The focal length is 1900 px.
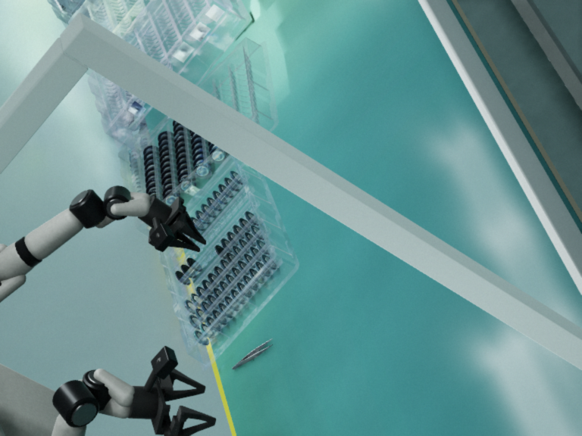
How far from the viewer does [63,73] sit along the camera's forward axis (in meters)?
2.233

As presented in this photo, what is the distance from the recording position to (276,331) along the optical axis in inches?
145.48

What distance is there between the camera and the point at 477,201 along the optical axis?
3.383m

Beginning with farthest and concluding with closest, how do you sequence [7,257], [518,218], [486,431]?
[7,257], [518,218], [486,431]

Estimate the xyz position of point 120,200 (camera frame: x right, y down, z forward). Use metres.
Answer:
(-0.348, -0.035, 3.865)

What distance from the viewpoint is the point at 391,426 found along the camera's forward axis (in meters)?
3.271

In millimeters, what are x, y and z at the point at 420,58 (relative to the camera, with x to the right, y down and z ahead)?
(257, -315, 3754)

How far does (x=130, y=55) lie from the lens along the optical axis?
2.242 meters

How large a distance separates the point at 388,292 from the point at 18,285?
880 mm

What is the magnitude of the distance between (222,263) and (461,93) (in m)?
0.649

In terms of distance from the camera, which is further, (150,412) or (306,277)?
(306,277)

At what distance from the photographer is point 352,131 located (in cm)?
382.7

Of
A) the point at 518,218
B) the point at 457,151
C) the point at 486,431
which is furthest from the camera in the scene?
the point at 457,151

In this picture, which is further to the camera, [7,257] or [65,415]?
[7,257]

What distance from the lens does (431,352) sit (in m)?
3.282

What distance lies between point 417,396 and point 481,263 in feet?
0.842

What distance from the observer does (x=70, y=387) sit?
3.233 m

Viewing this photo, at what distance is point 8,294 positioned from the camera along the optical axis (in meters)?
3.934

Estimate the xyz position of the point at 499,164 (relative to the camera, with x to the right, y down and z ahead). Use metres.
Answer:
(0.371, -0.095, 3.386)

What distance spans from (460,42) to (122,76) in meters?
1.436

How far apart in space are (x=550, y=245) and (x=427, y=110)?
57.0 cm

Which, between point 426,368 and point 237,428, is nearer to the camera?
point 426,368

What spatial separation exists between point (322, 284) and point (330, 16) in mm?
739
